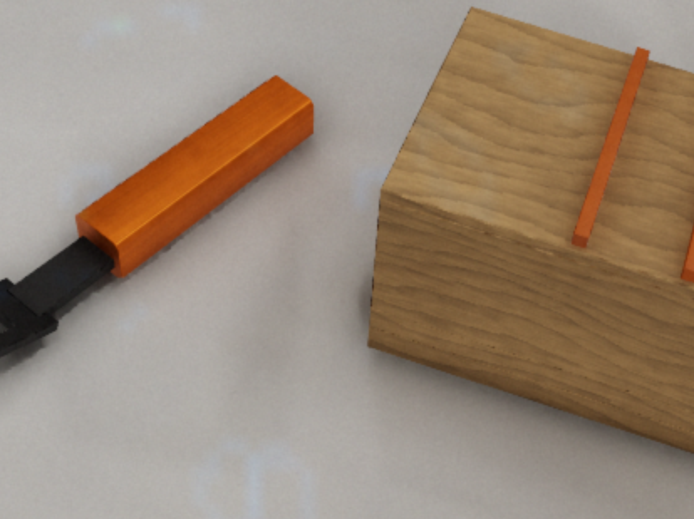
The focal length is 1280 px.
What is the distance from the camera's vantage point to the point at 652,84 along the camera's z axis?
0.26m

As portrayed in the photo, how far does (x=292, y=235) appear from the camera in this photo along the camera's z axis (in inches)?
11.91

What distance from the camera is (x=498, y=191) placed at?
241mm

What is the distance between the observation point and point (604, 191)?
23.8cm

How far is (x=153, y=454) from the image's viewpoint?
26.9 cm

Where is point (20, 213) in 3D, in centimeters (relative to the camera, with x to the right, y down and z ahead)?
(-7.3, -1.1, 30.4)

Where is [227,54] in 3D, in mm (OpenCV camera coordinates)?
(-31, -54, 337)

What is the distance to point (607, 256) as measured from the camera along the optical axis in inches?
9.14

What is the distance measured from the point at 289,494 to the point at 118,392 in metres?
0.04

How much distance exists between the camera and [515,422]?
274mm

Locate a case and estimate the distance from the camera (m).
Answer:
(668, 322), 0.239 m

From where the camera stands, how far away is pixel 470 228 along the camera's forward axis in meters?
0.24

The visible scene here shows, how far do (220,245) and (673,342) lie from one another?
0.359 ft

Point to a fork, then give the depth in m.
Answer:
(265,129), 0.303 m

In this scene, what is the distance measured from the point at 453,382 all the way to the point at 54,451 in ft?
0.27
